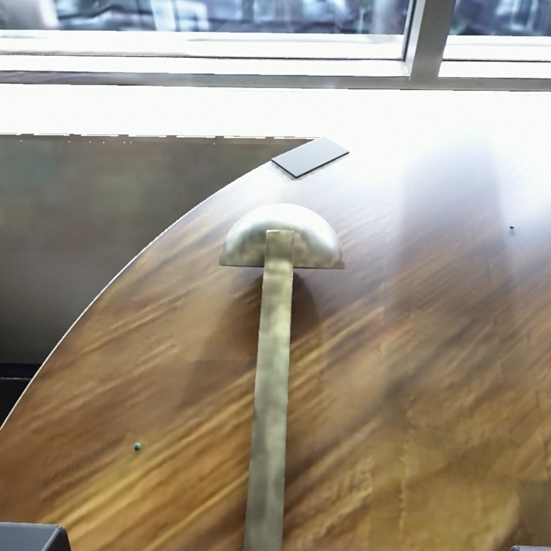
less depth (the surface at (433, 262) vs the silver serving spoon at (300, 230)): silver serving spoon at (300, 230)
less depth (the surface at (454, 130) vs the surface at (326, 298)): surface at (326, 298)
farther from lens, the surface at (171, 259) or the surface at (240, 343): surface at (171, 259)
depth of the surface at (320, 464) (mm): 224
